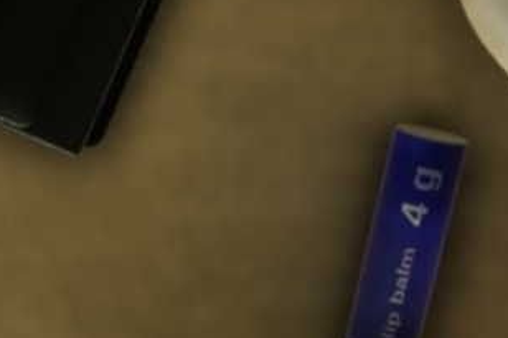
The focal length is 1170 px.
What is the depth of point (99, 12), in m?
0.25
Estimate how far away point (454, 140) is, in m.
0.26
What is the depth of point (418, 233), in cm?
26.0
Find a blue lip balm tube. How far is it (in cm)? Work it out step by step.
Position in the image: (434, 173)
Edges: (382, 336), (433, 128)
Apparent size = sqrt((433 - 382)**2 + (336 - 128)**2) = 214 px
Physical size ~ 4.8 cm
Depth = focal length * physical size / apparent size = 1170 * 4.8 / 214 = 26.2 cm
